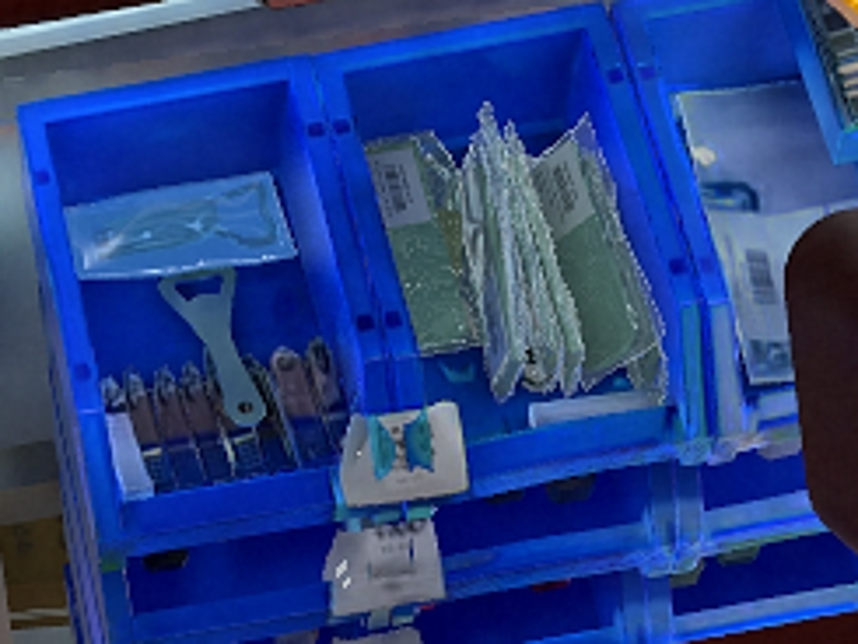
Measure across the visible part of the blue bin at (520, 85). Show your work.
Real span ~ 18.7 cm
Edges: (476, 24), (567, 475)
Span in pixels = sqrt((567 - 476)**2 + (475 - 24)**2) = 460 px
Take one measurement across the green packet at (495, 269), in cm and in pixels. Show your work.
Real span ~ 10.8 cm
Edges: (474, 133), (514, 382)
Span in pixels = sqrt((514 - 474)**2 + (382 - 133)**2) = 252 px
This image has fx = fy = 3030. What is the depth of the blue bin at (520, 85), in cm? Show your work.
Depth = focal length * real span / span in pixels = 3030 * 18.7 / 460 = 123.2 cm
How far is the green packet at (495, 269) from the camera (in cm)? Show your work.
Depth = focal length * real span / span in pixels = 3030 * 10.8 / 252 = 129.9 cm
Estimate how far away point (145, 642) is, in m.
1.277
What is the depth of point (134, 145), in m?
1.249
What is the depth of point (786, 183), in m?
1.267
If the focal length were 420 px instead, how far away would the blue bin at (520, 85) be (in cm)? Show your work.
Depth = focal length * real span / span in pixels = 420 * 18.7 / 460 = 17.1 cm
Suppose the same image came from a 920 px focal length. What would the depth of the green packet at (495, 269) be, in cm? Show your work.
Depth = focal length * real span / span in pixels = 920 * 10.8 / 252 = 39.4 cm
